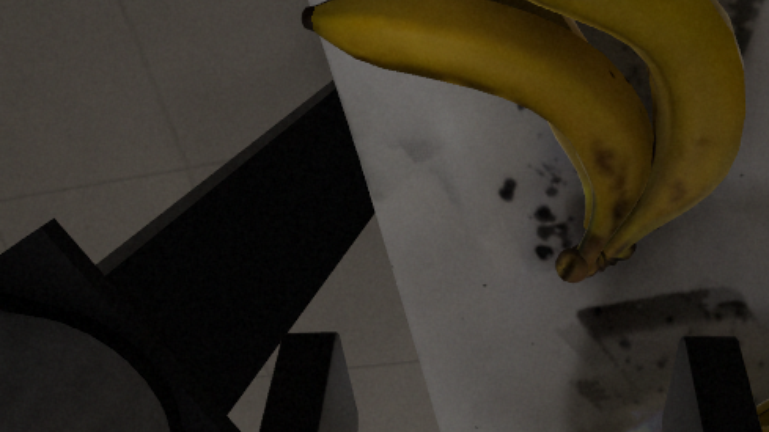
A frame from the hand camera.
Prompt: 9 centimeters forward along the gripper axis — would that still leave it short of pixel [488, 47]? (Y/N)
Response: Y

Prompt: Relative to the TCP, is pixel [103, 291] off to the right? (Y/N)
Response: N

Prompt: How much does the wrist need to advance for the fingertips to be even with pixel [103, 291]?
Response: 24.4 centimeters

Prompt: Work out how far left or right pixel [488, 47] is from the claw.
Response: 0.7 centimeters to the left

